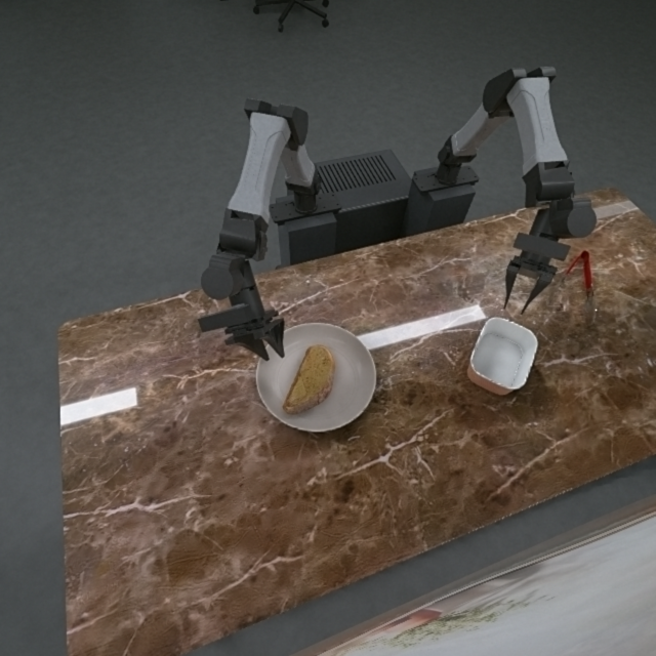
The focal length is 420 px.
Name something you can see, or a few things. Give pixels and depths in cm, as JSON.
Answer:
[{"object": "bread slice", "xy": [318, 367], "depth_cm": 89.6}, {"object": "light grey plate", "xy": [276, 378], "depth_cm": 91.0}]

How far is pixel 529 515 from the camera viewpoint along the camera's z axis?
4.874 feet

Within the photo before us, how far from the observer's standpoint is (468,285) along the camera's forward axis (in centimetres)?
107.7

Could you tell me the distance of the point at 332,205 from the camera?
1.200 metres

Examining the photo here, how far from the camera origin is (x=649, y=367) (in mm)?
968

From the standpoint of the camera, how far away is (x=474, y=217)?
2278 millimetres

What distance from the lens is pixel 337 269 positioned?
1090 millimetres

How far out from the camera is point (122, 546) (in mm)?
737

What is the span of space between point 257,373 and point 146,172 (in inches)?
77.94

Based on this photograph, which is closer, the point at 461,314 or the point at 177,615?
the point at 177,615

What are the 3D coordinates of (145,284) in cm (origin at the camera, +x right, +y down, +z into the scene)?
(-84.6, -20.1, 195.9)

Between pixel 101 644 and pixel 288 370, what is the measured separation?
549 mm

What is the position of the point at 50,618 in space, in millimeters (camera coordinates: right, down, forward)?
(-837, 877, 1278)

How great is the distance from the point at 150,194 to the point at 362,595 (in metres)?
2.116

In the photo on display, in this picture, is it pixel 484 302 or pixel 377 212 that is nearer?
pixel 484 302

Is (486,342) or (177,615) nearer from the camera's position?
(177,615)

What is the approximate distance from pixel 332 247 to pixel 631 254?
2.705 feet

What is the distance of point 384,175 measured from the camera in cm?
144.9
